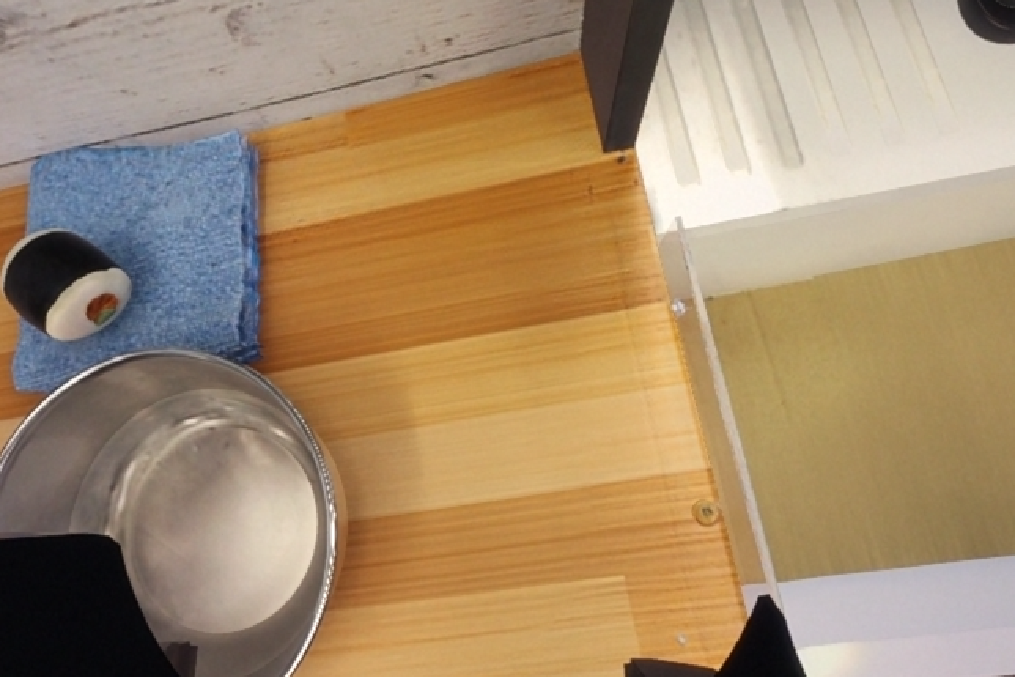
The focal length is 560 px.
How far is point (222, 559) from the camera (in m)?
0.20
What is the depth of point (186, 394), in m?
0.20
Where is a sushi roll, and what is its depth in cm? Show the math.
Pixel: (63, 285)
Endpoints: (26, 321), (98, 248)
Apparent size = √((98 - 26)² + (321 - 248)²) = 103 px
Real size ≈ 3.5 cm
Depth = focal length × real size / apparent size = 560 × 3.5 / 103 = 19.0 cm
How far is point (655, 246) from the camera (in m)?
0.21
